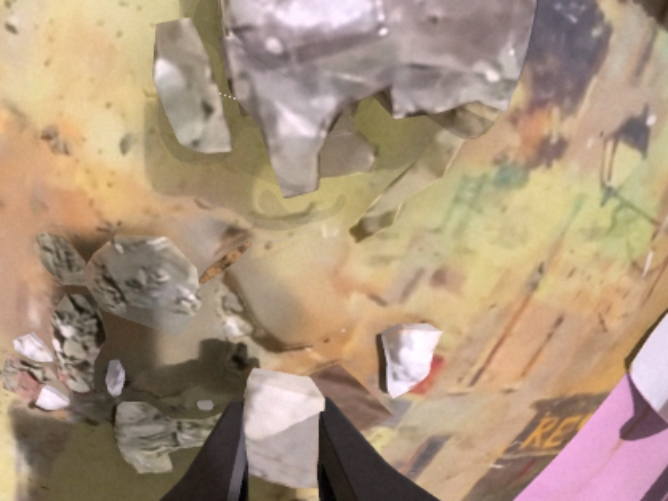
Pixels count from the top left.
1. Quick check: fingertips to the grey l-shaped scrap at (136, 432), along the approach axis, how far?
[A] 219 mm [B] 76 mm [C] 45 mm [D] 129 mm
C
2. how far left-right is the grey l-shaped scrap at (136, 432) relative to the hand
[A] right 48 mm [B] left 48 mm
B
